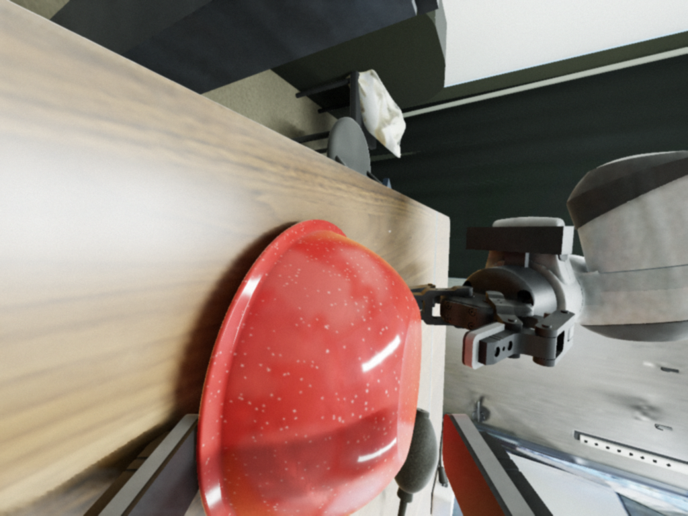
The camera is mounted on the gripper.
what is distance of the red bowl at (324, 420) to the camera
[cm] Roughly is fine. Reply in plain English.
Depth: 9 cm.
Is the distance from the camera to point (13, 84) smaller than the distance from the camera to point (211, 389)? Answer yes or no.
Yes.
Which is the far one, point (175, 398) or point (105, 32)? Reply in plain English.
point (105, 32)
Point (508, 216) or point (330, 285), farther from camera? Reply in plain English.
Point (508, 216) is further.
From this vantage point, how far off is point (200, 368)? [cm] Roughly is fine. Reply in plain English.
Approximately 10 cm.
